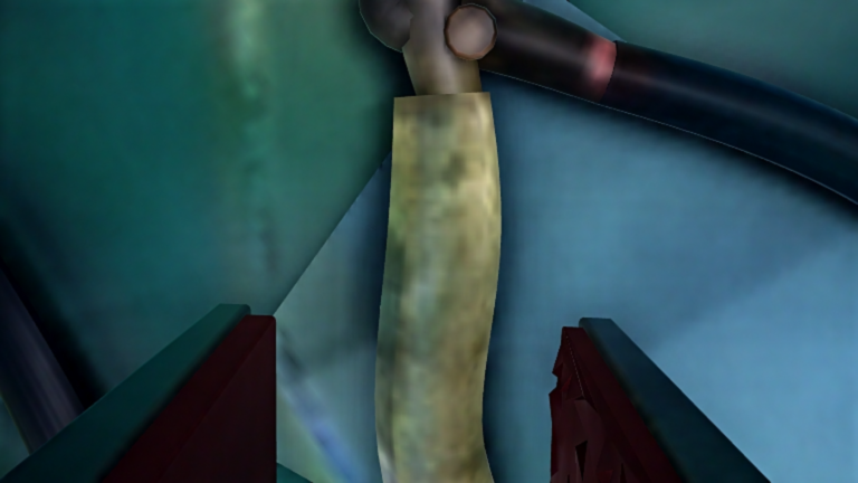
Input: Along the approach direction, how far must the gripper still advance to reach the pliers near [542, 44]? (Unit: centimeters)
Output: The fingertips would draw level with the pliers near [542, 44] after a forward move of 1.6 centimetres.
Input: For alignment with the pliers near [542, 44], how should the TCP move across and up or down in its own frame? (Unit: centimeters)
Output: To face the pliers near [542, 44] head-on, the hand should translate 1.5 centimetres to the right and 4.0 centimetres up.
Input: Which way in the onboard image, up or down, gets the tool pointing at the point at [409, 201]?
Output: Pointing the TCP at the point at [409, 201] means moving it in the image up.
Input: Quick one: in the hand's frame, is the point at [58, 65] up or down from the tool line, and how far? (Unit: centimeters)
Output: The gripper's vertical error to the point at [58, 65], expressed in its own frame, is 3.8 centimetres up.
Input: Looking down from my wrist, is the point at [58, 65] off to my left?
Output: Yep
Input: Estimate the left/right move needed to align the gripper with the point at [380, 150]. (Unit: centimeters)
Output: The arm's lateral step to align the jaws with the point at [380, 150] is 0.5 centimetres to the left.
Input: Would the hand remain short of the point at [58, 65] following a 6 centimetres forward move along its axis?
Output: Nope
